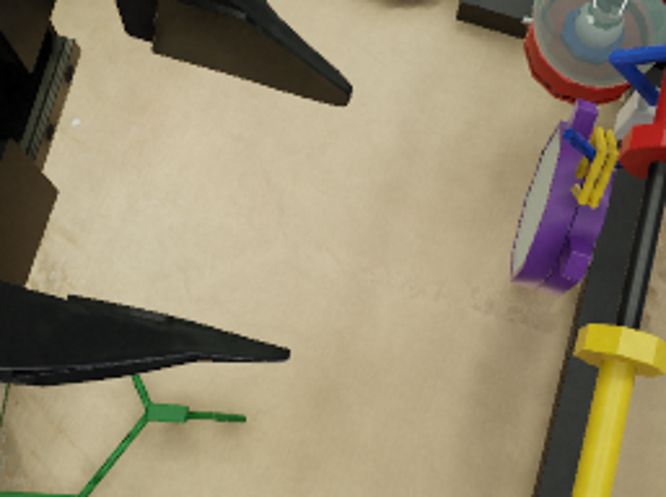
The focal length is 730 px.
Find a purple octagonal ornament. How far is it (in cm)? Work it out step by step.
Location: (550, 205)
Opposite edges: (541, 292), (594, 103)
Apparent span = sqrt((594 - 541)^2 + (292 - 103)^2) = 196 px
True span: about 9.4 cm
Depth = focal length * true span / apparent span = 730 * 9.4 / 196 = 35.0 cm
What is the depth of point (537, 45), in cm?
42.1
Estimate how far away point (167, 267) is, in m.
0.501
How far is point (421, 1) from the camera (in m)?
0.563
